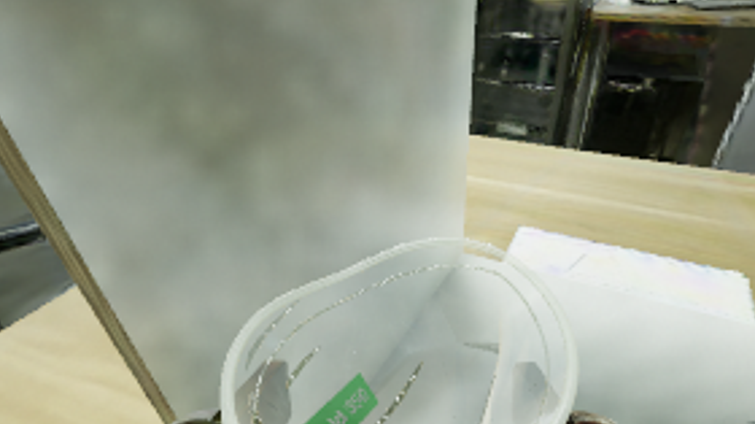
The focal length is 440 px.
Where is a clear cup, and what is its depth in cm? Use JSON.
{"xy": [273, 411], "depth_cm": 12.4}
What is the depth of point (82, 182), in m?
0.111
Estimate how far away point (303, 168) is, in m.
0.187
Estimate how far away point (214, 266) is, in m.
0.157
